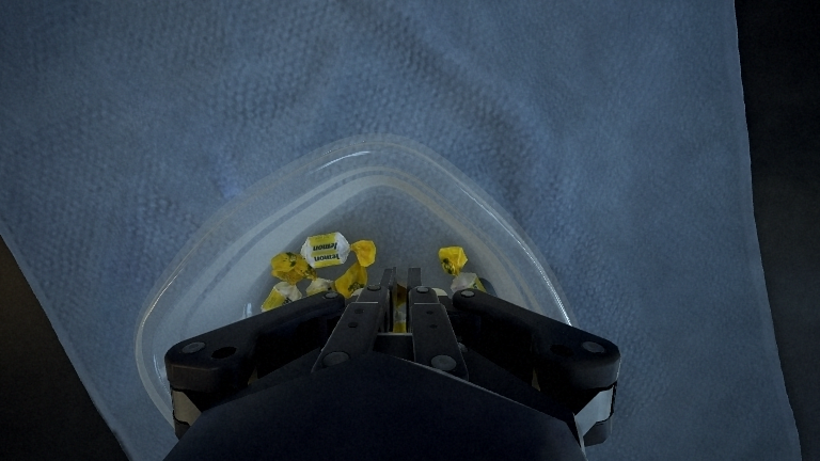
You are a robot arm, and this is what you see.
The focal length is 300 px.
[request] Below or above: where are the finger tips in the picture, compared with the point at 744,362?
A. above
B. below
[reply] A
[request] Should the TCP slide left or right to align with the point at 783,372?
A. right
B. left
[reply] A
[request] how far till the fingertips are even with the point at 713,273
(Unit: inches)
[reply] 0.2 inches
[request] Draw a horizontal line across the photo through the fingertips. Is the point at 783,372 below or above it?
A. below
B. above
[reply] A
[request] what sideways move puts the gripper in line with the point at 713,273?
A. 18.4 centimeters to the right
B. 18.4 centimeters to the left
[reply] A
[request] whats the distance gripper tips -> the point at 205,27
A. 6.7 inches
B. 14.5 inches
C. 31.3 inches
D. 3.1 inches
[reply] A
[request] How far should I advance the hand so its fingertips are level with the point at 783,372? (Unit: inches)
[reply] 0.3 inches
